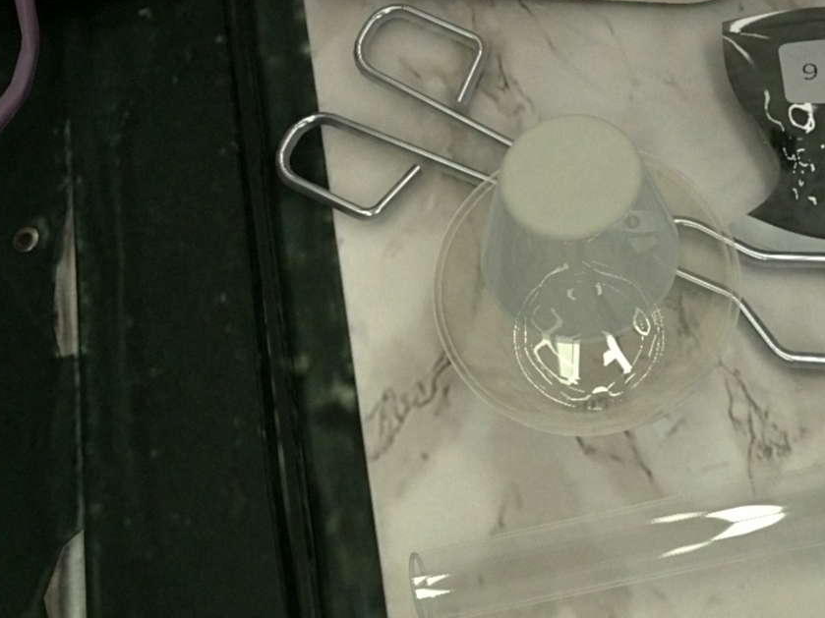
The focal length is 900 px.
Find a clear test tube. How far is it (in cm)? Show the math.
Pixel: (667, 525)
Edges: (732, 483), (748, 558)
Span in pixels = √((748 - 732)² + (558 - 483)²) = 77 px
True span ≈ 1.9 cm
Depth = focal length × true span / span in pixels = 900 × 1.9 / 77 = 22.2 cm
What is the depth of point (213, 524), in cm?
27.2
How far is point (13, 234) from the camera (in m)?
0.319
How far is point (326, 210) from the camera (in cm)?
31.4
